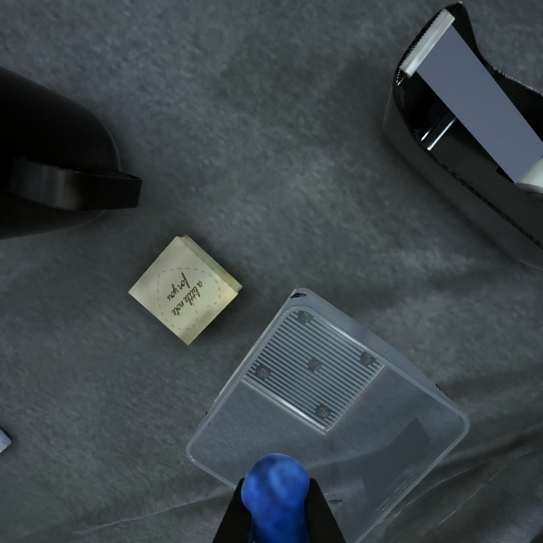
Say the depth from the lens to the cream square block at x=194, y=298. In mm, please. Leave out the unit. 209
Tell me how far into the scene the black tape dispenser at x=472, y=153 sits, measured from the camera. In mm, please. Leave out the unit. 158
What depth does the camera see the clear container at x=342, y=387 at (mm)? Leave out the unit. 232
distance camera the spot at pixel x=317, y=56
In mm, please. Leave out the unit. 195
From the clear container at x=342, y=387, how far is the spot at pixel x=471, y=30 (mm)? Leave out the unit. 204
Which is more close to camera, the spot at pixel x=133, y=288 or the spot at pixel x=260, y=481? spot at pixel x=260, y=481
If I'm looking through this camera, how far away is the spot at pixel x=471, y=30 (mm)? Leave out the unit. 139
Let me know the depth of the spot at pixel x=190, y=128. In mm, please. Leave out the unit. 210
